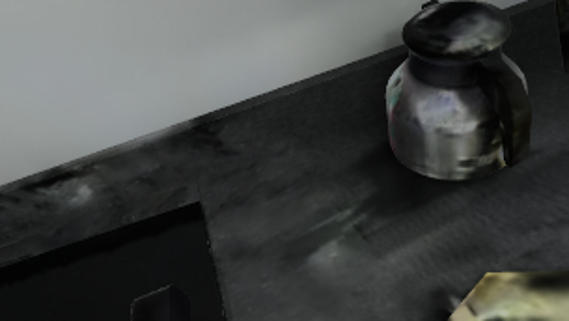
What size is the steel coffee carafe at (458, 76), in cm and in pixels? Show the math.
Physical size: about 21.8 cm
Edge pixels: (458, 0), (458, 180)
Size in pixels = 180 - 0 = 180 px
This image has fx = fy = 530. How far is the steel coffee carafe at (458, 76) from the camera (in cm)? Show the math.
Depth = focal length * physical size / size in pixels = 530 * 21.8 / 180 = 64.2 cm
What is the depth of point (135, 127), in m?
0.758
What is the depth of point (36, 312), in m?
0.714
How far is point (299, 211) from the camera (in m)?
0.712
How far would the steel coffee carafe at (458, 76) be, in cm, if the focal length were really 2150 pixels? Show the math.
Depth = focal length * physical size / size in pixels = 2150 * 21.8 / 180 = 260.4 cm
